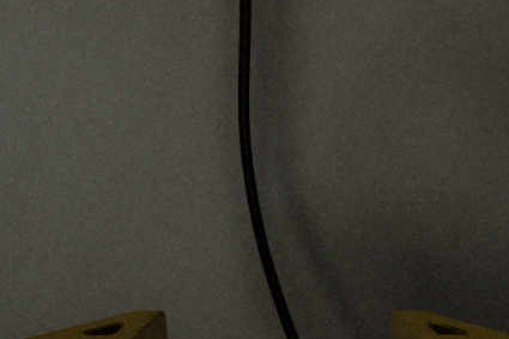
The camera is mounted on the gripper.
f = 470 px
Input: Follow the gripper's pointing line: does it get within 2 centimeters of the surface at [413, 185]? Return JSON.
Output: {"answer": false}
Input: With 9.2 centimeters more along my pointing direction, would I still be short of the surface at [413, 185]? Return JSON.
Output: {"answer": false}
